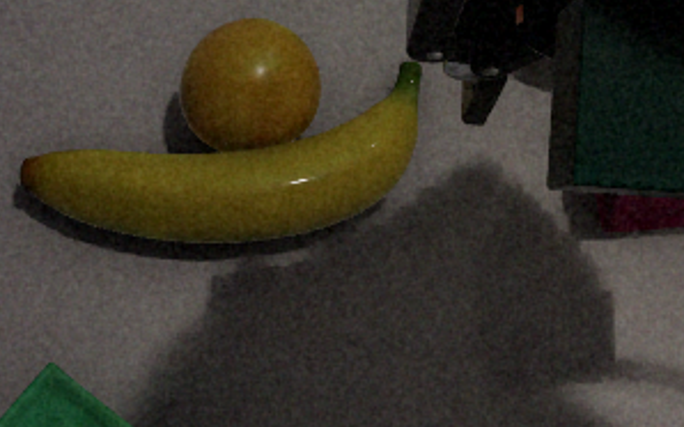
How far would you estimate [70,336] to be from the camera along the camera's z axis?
1.680ft

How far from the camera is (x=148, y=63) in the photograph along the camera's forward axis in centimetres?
56.4

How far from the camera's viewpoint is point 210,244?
534 millimetres

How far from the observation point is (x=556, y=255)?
1.794ft

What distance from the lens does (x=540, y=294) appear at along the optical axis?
0.539 m

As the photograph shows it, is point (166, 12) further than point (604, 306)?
Yes

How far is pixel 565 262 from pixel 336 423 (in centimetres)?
12.6

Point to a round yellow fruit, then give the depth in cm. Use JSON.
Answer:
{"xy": [242, 106], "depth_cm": 50.4}

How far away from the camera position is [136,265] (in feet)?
1.728

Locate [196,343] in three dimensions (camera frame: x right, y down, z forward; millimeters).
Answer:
(-62, 55, 516)

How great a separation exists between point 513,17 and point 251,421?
0.733ft

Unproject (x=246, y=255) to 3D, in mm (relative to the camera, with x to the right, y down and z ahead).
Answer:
(-42, 19, 533)

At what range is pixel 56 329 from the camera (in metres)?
0.513

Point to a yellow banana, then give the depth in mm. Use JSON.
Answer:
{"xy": [359, 171], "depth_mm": 516}

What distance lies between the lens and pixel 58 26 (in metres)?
0.567

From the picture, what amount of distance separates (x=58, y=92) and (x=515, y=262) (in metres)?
0.220

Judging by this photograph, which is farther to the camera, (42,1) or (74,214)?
(42,1)

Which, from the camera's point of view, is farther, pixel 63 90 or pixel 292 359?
pixel 63 90

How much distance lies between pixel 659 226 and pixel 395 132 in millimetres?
126
